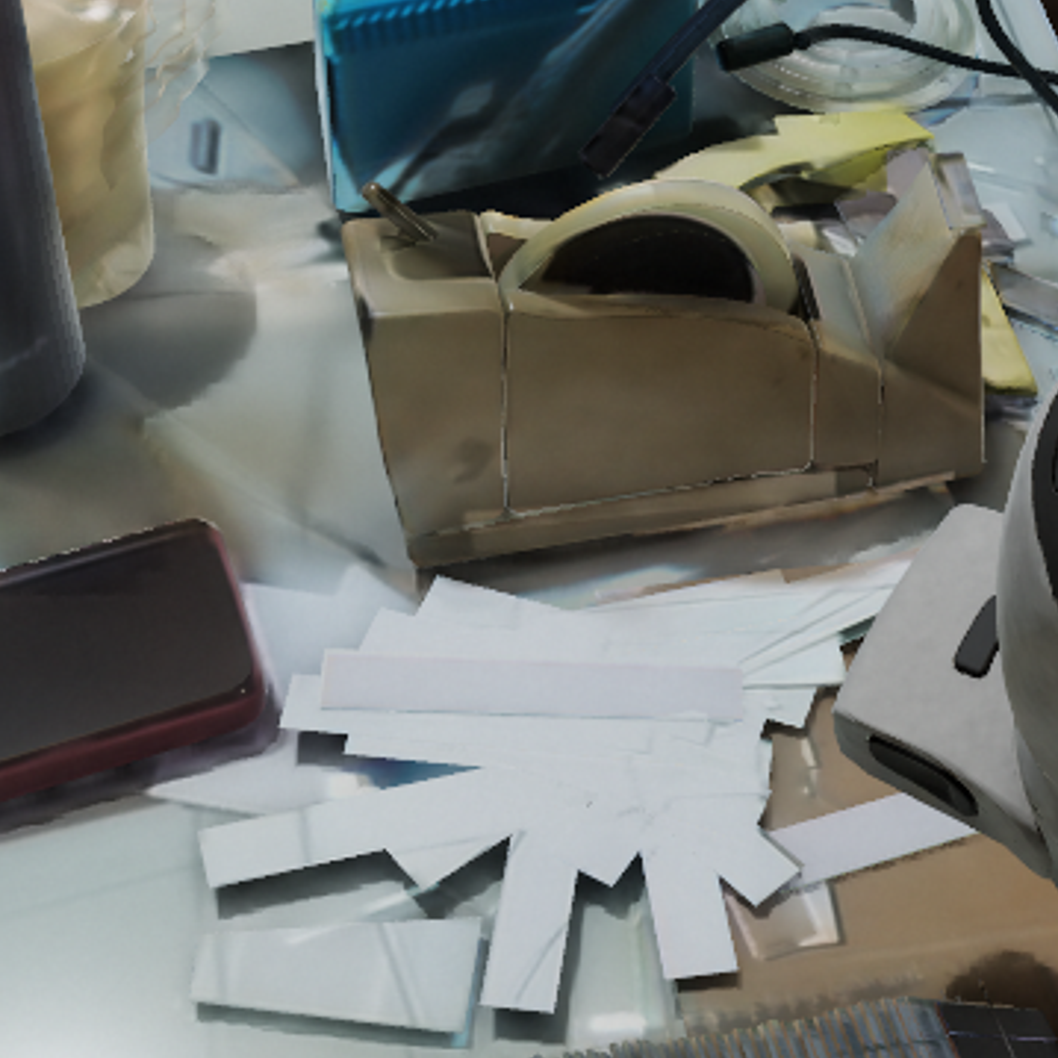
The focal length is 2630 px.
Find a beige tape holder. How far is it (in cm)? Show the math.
Location: (867, 375)
Endpoints: (368, 380), (981, 282)
Span in pixels = sqrt((981 - 368)^2 + (380 - 282)^2) = 621 px
True span: about 19.5 cm
Depth = focal length * true span / span in pixels = 2630 * 19.5 / 621 = 82.6 cm
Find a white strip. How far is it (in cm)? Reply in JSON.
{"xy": [888, 823], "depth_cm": 78.1}
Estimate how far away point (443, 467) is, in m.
0.821
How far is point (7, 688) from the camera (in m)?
0.781
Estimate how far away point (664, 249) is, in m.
0.812
